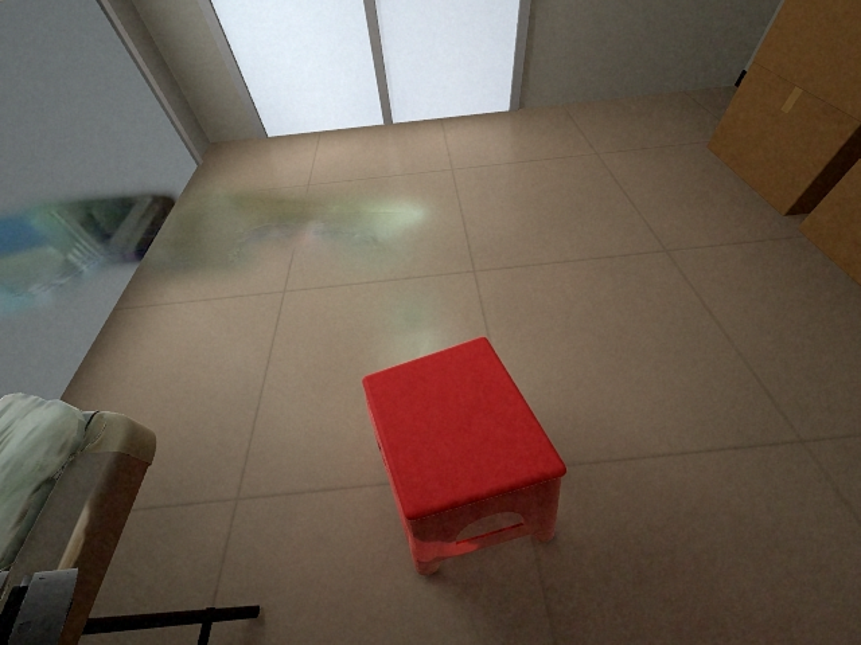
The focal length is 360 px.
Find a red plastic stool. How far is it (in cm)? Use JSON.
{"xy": [437, 452], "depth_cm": 61.9}
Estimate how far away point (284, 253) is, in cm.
166.3
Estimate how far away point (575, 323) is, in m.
1.31
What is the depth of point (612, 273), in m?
1.45
